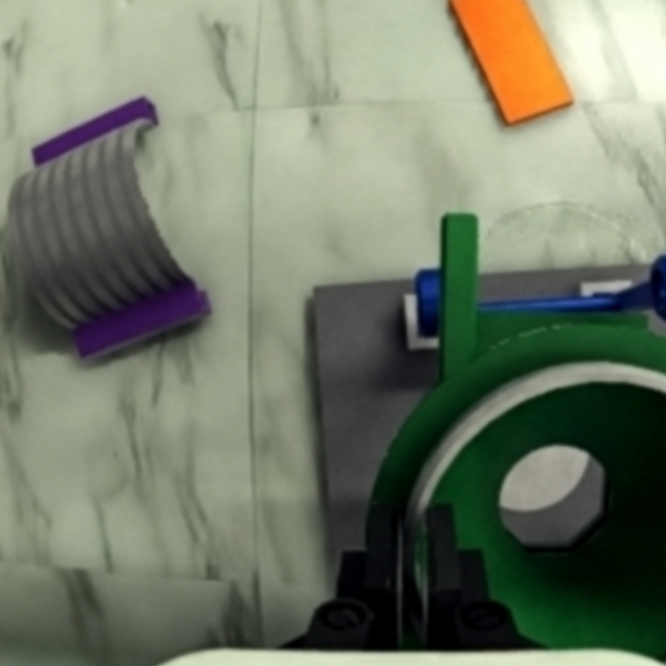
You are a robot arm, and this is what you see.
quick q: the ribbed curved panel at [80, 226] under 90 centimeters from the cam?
Yes
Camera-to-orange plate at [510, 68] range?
41.6 centimeters
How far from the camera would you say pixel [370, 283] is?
41.7 centimeters
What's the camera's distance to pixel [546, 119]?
41.8 centimeters
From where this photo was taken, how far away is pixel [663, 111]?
40.6 centimeters
